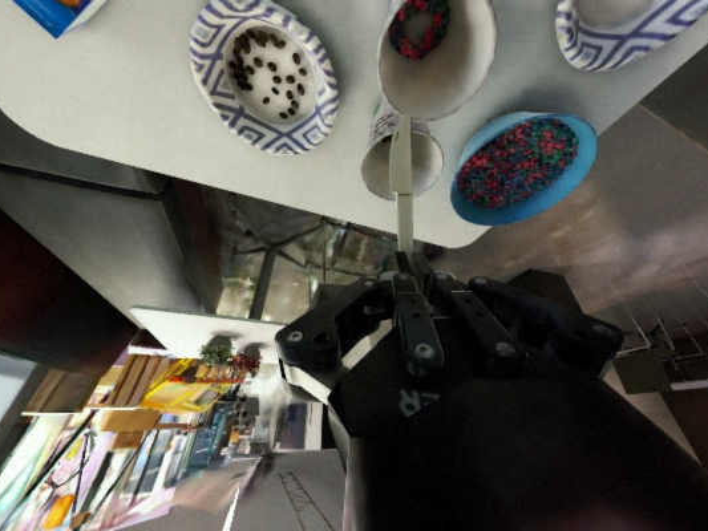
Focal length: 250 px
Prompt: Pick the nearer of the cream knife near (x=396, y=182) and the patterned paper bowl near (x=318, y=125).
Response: cream knife

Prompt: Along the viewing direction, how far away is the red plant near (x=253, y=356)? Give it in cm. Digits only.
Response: 123.8

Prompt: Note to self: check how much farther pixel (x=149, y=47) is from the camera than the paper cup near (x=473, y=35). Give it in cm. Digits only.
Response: 8.4

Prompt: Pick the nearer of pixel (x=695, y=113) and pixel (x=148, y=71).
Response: pixel (x=148, y=71)

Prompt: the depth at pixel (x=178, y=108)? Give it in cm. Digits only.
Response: 33.3

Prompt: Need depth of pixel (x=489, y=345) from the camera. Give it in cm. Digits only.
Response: 7.6

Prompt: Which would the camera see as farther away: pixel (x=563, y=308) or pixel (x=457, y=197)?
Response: pixel (x=457, y=197)

